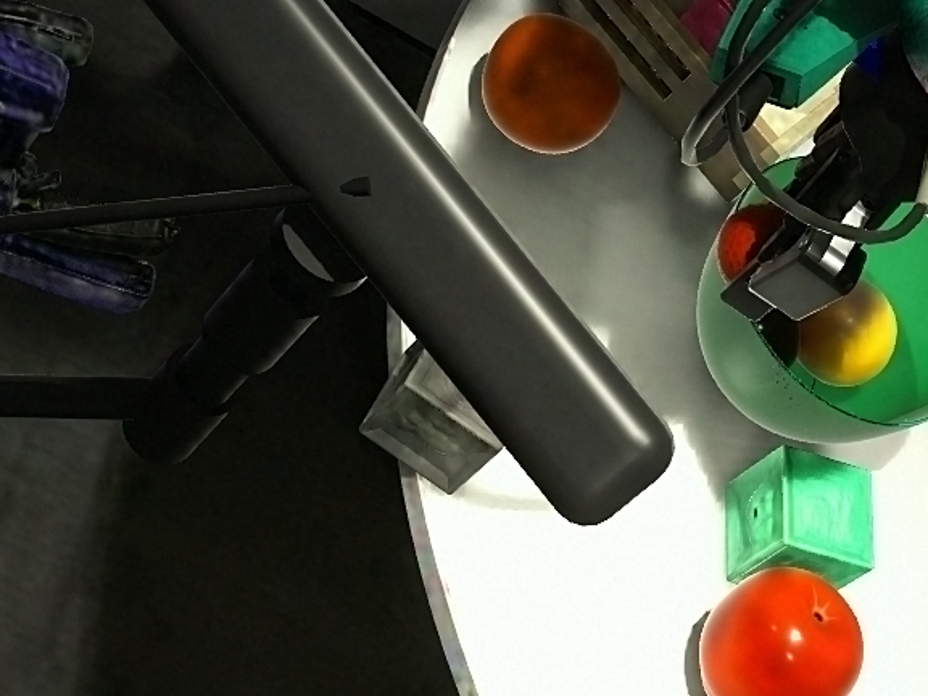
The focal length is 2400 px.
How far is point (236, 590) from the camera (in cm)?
189.6
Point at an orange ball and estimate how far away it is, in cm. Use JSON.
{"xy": [569, 95], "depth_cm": 119.8}
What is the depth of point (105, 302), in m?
1.127
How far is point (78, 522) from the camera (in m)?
1.853
